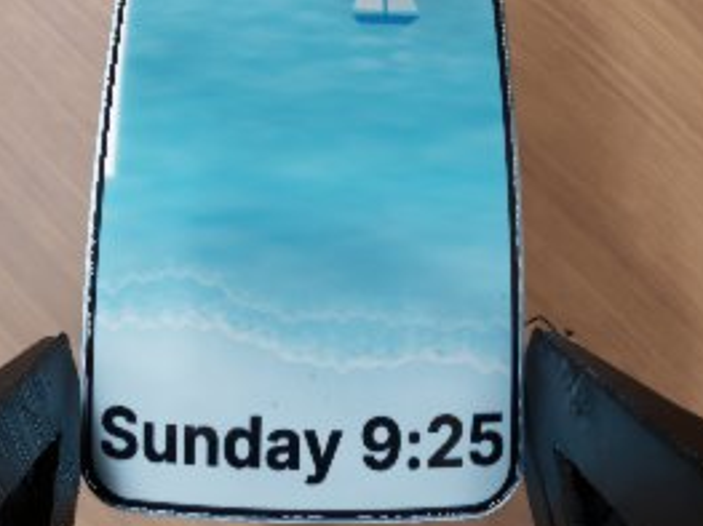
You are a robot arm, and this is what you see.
Say which is more distant from the camera: the spot at pixel [477, 190] or the spot at pixel [680, 142]. Return JSON.
Answer:
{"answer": "spot at pixel [680, 142]"}
Please tell me the depth of the spot at pixel [290, 308] as seen from the camera. In cm, please. Round it. Return JSON.
Answer:
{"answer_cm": 10}
Distance of the spot at pixel [282, 263] from the lens, in cm? Round it. Return JSON.
Answer:
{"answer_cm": 10}
Camera distance of the spot at pixel [431, 84], in cm? Round it. Return JSON.
Answer:
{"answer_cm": 10}
Report the depth value at the spot at pixel [191, 57]. In cm, please. Round it. Return JSON.
Answer:
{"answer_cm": 10}
So how far away from us is the spot at pixel [370, 516] in this picture, in cm? Round it. Return JSON.
Answer:
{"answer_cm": 10}
